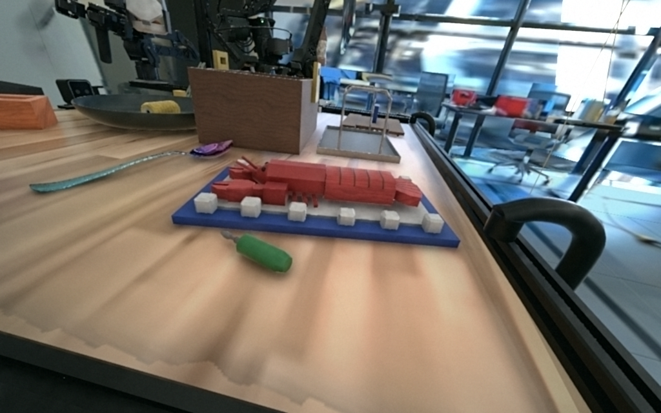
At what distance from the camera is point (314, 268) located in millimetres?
164

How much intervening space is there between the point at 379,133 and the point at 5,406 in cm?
59.7

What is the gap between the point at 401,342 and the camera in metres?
0.12

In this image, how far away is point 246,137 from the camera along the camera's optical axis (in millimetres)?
371

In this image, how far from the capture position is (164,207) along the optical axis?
0.21m

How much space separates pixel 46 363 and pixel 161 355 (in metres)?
0.04

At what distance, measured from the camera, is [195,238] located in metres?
0.18

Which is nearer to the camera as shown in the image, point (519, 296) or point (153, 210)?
point (519, 296)

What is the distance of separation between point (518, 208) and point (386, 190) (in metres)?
0.10

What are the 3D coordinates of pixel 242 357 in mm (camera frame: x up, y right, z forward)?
(-69, -40, 109)

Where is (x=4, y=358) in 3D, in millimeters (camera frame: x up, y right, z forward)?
(-53, -113, 84)

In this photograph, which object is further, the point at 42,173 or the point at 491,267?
the point at 42,173

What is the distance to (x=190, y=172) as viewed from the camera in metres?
0.28

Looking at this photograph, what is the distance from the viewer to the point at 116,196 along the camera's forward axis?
219mm

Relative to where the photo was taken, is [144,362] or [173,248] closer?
[144,362]

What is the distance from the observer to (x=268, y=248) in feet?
0.51

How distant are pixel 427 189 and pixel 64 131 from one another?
544 mm
